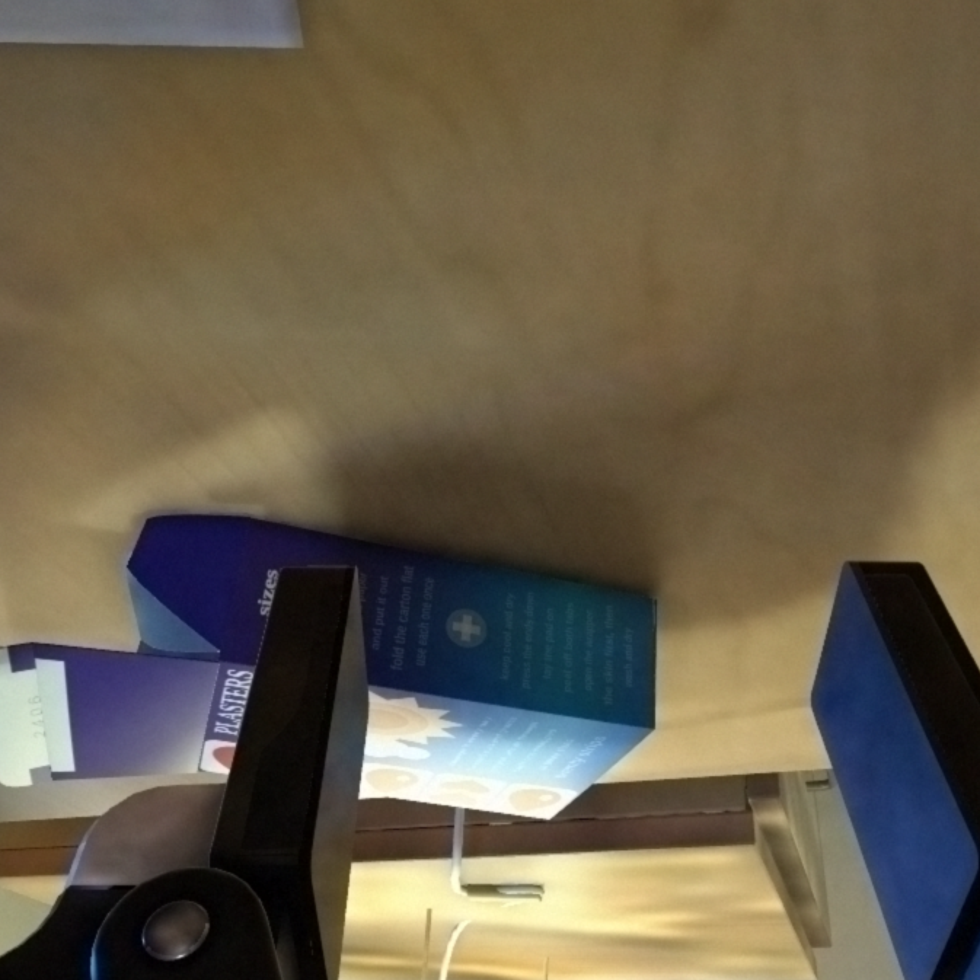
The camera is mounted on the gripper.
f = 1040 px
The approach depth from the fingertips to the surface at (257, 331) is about 7.7 cm.
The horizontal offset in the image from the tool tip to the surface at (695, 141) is 1.7 cm right.
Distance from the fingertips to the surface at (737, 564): 12.8 cm.
